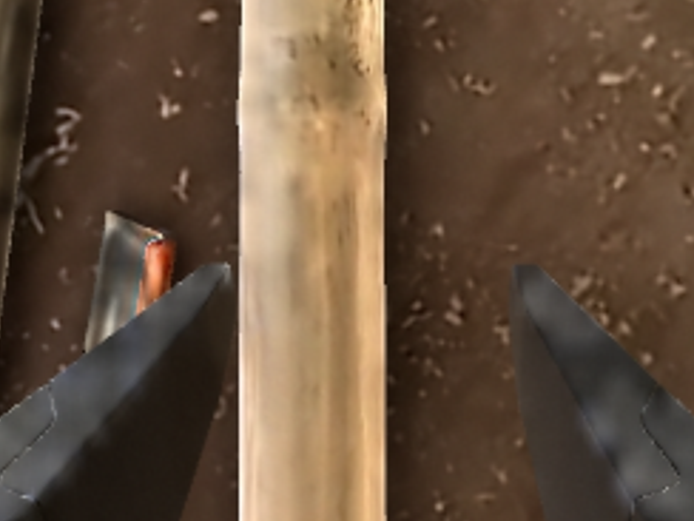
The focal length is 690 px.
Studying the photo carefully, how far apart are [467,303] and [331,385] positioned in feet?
0.144

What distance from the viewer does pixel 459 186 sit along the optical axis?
0.174 meters

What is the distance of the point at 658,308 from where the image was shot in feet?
0.533

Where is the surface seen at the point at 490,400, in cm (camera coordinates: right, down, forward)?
(3.7, 3.4, 17.7)

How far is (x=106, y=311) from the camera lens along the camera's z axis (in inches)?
7.71

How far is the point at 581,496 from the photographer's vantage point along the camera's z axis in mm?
81

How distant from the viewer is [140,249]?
0.629ft

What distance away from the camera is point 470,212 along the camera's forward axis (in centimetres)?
17.4

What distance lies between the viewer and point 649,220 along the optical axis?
0.161m

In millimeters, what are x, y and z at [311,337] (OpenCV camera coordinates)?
(-7, 16, 152)

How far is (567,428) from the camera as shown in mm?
84

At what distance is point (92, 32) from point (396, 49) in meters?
0.091

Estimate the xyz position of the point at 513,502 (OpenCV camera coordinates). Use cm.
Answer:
(4.2, 5.9, 17.8)

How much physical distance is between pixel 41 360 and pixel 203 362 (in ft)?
0.421

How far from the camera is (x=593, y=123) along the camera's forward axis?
16.2cm
